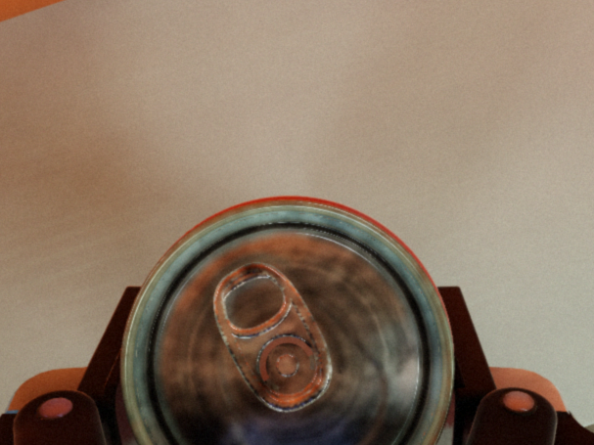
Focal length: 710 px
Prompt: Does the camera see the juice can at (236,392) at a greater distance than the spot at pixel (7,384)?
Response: No.

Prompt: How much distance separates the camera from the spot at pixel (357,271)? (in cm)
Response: I'd say 11.6 centimetres.

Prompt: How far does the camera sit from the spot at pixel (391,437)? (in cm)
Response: Around 11.4 centimetres.

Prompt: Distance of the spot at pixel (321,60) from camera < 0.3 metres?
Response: Yes.

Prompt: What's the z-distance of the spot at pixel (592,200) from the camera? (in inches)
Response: Close to 9.5 inches.

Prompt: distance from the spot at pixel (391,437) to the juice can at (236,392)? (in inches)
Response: My estimate is 1.0 inches.

